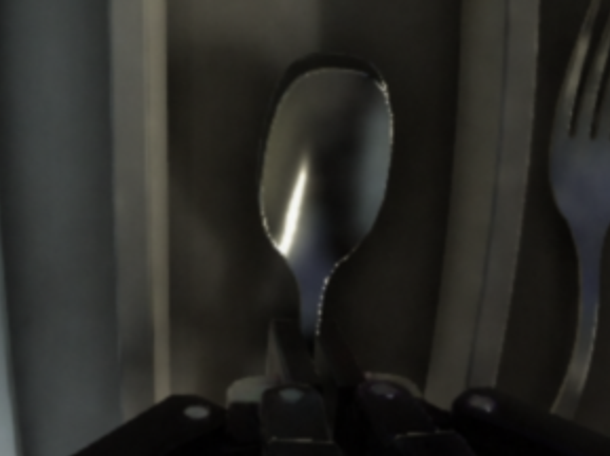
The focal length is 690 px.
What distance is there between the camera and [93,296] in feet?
0.580

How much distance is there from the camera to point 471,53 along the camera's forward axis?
156 mm

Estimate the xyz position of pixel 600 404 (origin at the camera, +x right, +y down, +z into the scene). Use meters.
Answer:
(0.094, 0.052, 0.198)

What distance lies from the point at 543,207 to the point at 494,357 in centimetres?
4.7

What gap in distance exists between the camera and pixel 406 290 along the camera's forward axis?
181 millimetres

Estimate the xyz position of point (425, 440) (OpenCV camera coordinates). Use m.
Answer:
(0.020, 0.034, 0.107)

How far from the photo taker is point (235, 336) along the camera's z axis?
0.180m

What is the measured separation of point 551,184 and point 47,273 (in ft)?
0.442

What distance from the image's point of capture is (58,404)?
7.27 inches

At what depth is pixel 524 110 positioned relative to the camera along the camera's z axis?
13.9cm

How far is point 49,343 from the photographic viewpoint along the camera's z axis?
0.179m

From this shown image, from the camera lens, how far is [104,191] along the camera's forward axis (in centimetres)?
17.0
